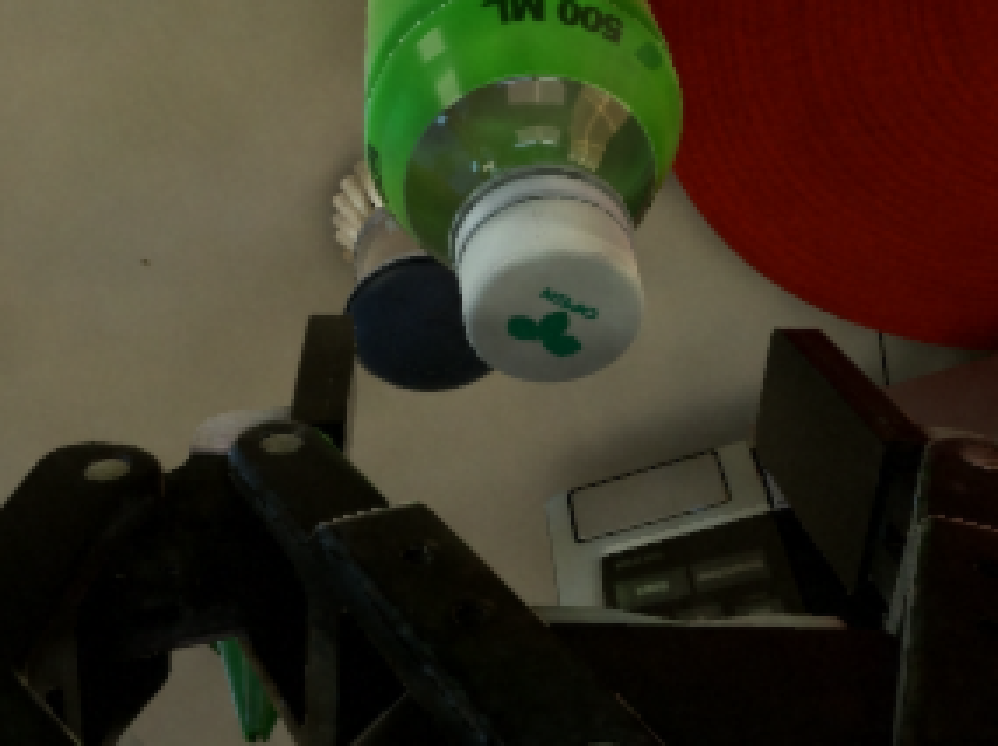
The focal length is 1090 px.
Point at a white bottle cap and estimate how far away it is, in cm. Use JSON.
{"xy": [548, 274], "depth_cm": 17.3}
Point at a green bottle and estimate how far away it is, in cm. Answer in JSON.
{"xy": [520, 5], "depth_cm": 20.1}
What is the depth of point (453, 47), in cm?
20.2
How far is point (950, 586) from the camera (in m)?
0.093
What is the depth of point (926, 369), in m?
0.466
